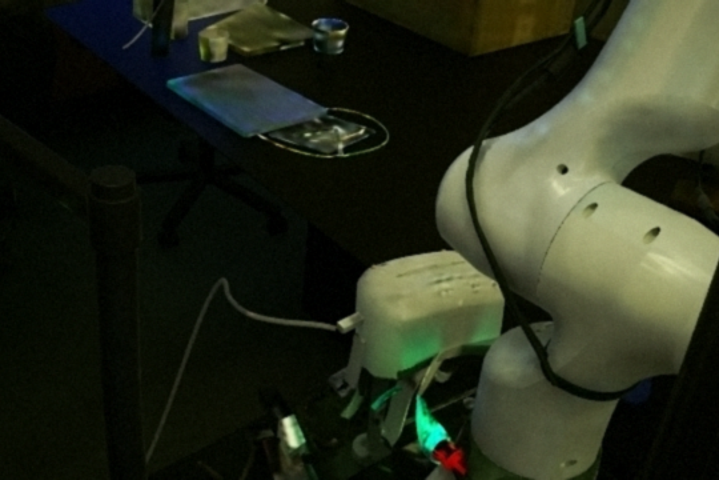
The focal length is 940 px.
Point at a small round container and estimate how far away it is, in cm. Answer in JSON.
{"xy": [334, 36], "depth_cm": 227.7}
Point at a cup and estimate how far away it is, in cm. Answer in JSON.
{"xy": [217, 42], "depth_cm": 218.1}
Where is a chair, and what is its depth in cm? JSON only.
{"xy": [208, 174], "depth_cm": 300.8}
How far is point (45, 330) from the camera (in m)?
2.489
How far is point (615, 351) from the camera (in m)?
0.667
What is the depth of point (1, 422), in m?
2.198
